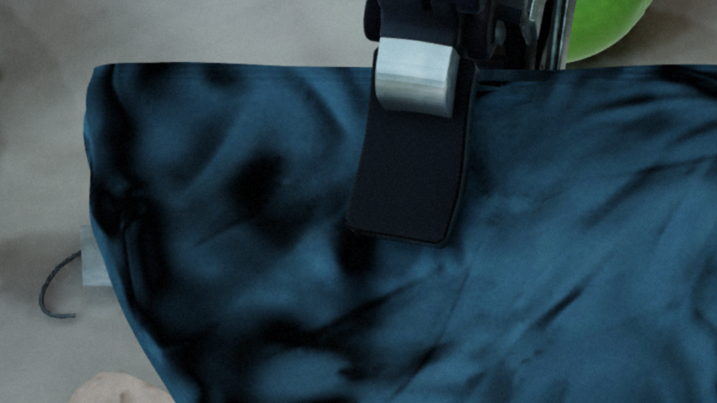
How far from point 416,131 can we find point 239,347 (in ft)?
0.186

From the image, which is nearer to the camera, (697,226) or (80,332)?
(697,226)

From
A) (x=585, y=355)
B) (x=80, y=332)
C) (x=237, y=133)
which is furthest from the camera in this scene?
(x=80, y=332)

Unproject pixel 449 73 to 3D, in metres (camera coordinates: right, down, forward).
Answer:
(0.018, -0.026, 0.606)

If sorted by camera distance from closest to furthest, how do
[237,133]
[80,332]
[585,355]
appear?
[585,355] → [237,133] → [80,332]

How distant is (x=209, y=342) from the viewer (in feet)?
2.009

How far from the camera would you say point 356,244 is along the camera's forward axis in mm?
624

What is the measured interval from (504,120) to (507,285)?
0.044 m

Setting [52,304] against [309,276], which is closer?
[309,276]

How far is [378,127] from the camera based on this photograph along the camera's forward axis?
61.9cm

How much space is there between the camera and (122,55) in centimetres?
102.0

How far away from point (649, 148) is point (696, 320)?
0.040 metres

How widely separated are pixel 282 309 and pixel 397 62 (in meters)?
0.056

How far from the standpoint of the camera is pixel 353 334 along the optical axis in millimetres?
619

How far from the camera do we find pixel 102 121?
2.144 ft

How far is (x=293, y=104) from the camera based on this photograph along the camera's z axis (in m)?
0.647

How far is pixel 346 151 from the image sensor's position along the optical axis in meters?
0.641

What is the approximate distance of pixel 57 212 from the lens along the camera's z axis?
952mm

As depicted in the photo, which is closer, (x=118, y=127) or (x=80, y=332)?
(x=118, y=127)

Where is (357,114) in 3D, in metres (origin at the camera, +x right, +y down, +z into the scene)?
(0.000, -0.018, 0.644)

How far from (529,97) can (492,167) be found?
20 millimetres

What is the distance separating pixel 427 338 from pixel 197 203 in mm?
56

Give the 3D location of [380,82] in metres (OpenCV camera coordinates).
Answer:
(0.004, -0.024, 0.608)
